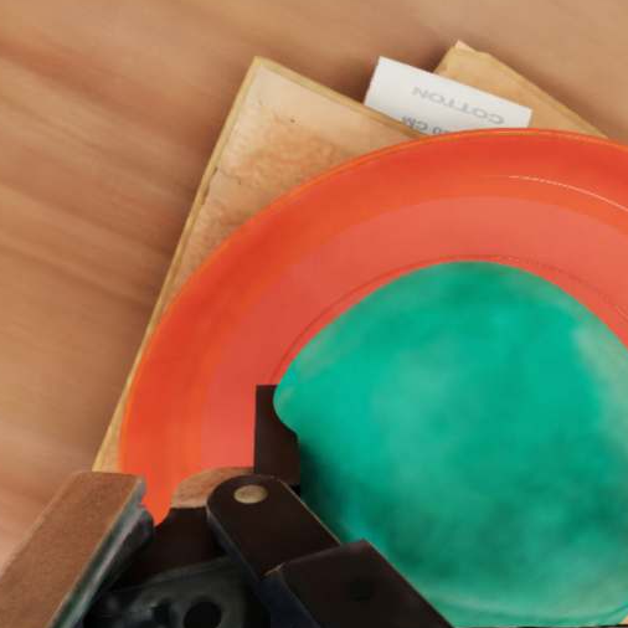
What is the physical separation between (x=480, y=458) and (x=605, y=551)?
0.84 inches

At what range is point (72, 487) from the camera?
0.374 ft

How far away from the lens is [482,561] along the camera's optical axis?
0.394 feet

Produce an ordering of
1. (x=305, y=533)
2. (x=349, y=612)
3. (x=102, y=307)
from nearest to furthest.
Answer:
(x=349, y=612) < (x=305, y=533) < (x=102, y=307)

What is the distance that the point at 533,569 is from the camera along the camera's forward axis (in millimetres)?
121

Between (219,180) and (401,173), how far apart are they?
4.7cm

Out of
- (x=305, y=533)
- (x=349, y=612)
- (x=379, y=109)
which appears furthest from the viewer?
(x=379, y=109)

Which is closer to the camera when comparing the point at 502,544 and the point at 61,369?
the point at 502,544

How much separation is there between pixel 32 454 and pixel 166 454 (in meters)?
0.058

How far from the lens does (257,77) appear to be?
22.1 cm

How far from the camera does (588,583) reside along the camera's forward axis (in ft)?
0.402

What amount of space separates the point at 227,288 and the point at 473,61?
0.084 m

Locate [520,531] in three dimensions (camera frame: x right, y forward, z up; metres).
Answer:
(0.027, 0.120, -0.029)

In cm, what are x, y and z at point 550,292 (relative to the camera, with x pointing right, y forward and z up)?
(3.5, 13.8, 0.3)

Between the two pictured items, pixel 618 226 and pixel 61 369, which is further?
pixel 61 369

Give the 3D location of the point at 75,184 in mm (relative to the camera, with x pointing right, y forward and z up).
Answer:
(-66, 250, 35)

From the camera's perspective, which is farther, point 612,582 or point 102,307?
point 102,307

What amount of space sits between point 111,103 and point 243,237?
6.2 cm

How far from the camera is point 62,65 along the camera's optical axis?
23.8cm

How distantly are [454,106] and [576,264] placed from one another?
51 mm

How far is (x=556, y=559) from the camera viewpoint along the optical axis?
12.1cm

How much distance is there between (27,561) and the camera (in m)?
0.099

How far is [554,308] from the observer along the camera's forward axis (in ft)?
0.437
